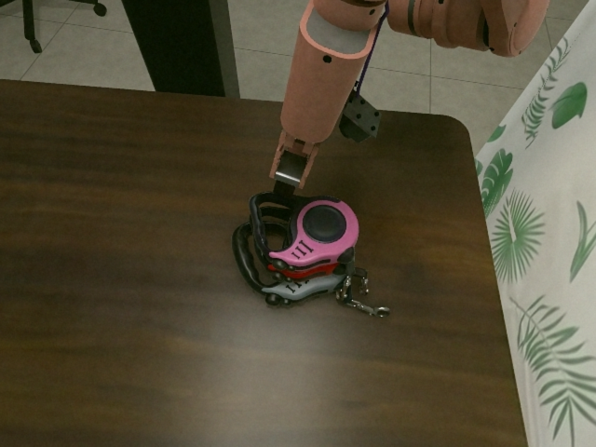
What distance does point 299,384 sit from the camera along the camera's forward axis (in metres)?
0.422

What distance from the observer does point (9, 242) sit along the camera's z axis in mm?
494

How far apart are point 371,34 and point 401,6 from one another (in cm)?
18.3

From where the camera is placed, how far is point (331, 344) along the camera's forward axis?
444mm

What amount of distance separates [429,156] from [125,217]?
45.3cm

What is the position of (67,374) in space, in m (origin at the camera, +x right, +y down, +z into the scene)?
(-0.255, 0.167, 0.419)

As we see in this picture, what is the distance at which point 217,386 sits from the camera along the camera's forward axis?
16.46 inches

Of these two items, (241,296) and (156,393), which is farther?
(241,296)

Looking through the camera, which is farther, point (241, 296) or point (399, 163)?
point (399, 163)

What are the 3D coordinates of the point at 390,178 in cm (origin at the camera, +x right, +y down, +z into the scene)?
(13.7, -6.7, 56.2)

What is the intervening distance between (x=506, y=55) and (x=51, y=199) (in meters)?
0.570

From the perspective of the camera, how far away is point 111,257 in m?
0.488

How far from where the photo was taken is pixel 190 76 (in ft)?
2.296

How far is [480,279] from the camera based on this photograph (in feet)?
1.603

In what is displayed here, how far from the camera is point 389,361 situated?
0.436 meters

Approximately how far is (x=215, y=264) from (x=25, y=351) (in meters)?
0.230

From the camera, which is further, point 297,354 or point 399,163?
point 399,163
